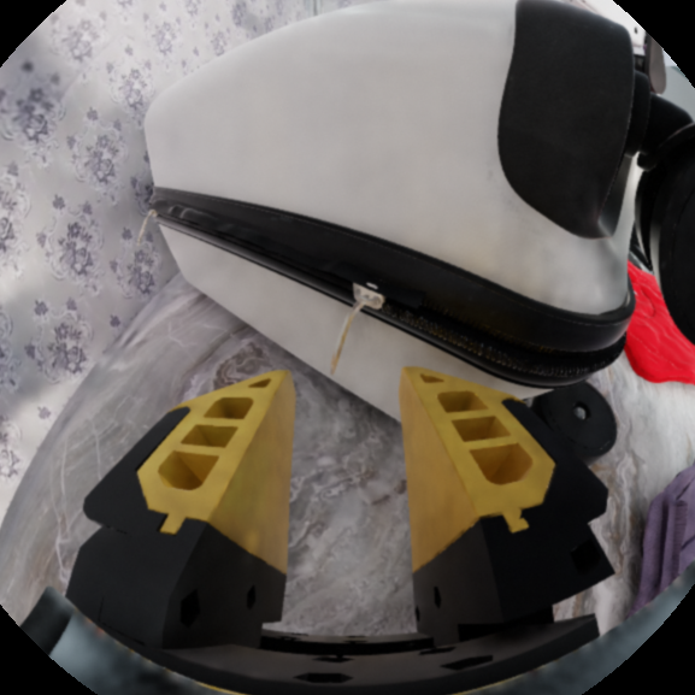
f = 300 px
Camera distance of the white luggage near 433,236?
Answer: approximately 78 mm
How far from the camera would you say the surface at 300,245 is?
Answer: approximately 109 mm
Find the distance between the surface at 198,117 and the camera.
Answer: approximately 111 mm
